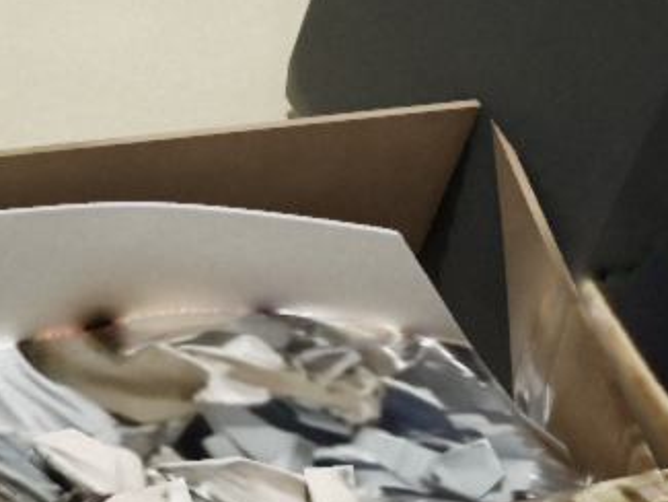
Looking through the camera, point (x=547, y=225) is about 1033 millimeters away.
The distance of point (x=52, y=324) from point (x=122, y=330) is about 36 millimeters.
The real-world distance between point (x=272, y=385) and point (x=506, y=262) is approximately 244 millimeters.
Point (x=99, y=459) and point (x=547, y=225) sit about 324 millimeters from each other.
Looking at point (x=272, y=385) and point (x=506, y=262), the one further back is point (x=506, y=262).
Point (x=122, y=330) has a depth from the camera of 901 millimeters.
